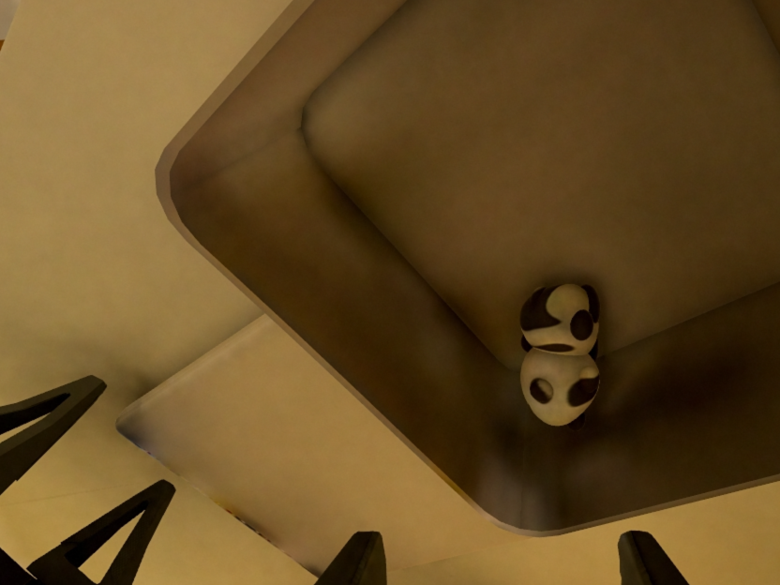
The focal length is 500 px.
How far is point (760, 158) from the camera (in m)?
0.169
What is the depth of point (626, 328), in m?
0.215
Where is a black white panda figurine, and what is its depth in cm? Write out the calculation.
Location: (553, 379)
Opposite edges: (558, 425), (560, 284)
Size in the image = sqrt((560 - 558)^2 + (425 - 284)^2) = 141 px
True size ≈ 5.4 cm
Distance from the camera = focal length * true size / size in the image = 500 * 5.4 / 141 = 19.1 cm
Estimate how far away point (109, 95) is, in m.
0.207
